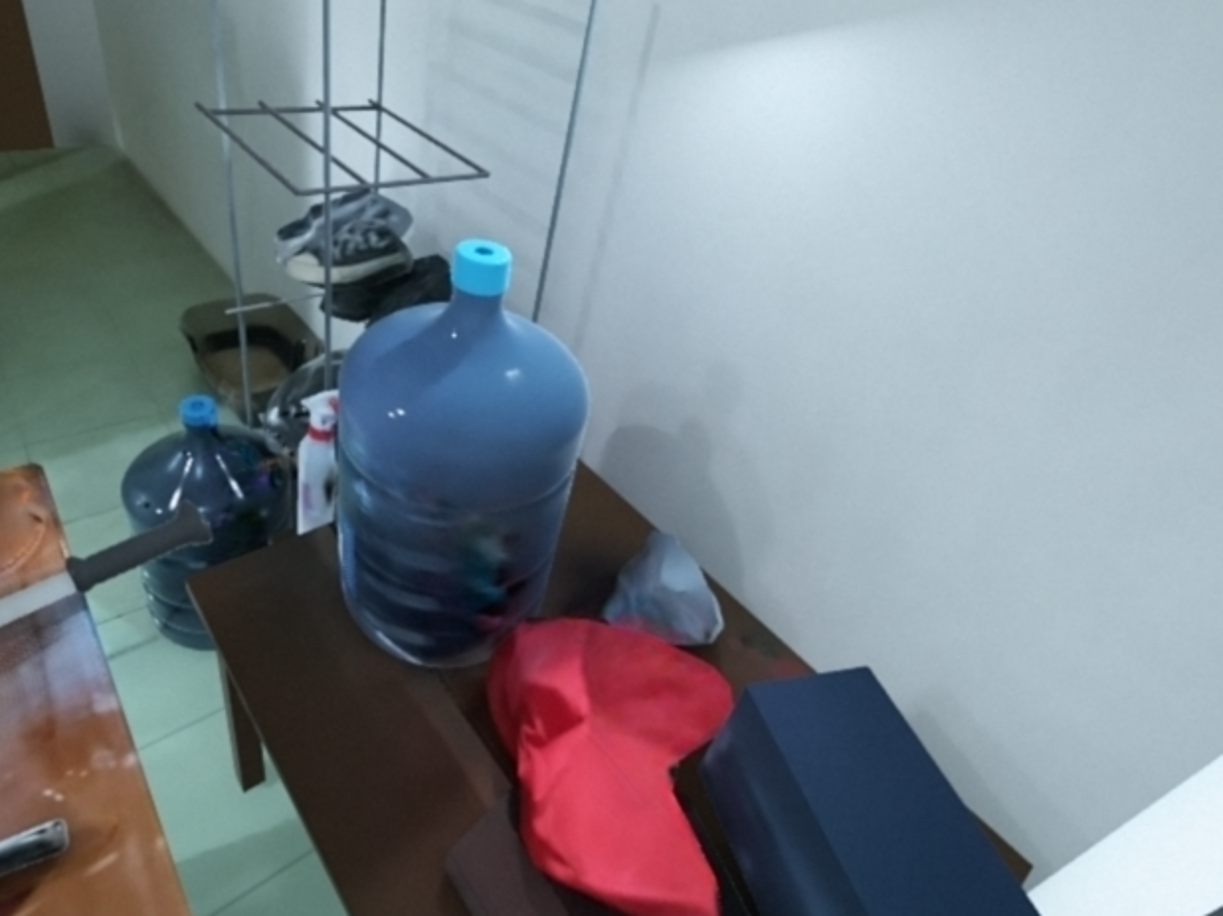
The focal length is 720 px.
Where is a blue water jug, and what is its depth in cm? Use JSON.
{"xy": [471, 410], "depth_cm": 69.3}
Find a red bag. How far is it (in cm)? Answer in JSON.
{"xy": [628, 727], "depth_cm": 76.8}
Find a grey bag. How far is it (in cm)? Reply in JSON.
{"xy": [677, 616], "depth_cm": 94.6}
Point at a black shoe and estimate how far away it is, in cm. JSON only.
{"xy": [380, 297], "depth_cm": 127.9}
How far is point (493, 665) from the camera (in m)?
0.895
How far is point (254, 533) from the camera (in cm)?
130.1
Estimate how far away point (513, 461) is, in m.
0.705
